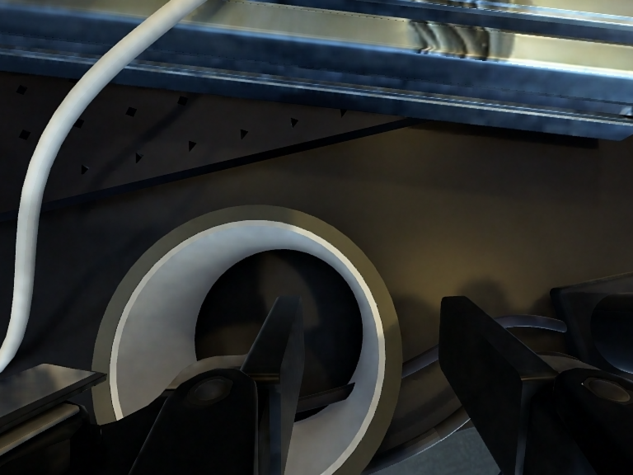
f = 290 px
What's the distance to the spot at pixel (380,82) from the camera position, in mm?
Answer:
132
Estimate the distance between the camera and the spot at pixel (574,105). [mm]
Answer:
124
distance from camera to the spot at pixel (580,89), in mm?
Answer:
106
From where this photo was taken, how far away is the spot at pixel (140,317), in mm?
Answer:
97
